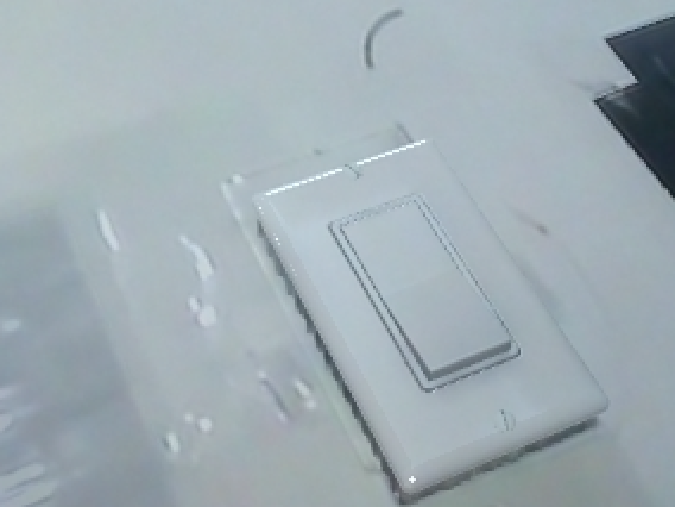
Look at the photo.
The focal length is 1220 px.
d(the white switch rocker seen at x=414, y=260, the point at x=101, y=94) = 0.147 m
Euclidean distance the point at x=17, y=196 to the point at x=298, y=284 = 0.113 m
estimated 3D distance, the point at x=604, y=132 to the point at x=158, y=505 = 0.214 m
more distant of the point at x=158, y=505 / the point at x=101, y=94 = the point at x=101, y=94
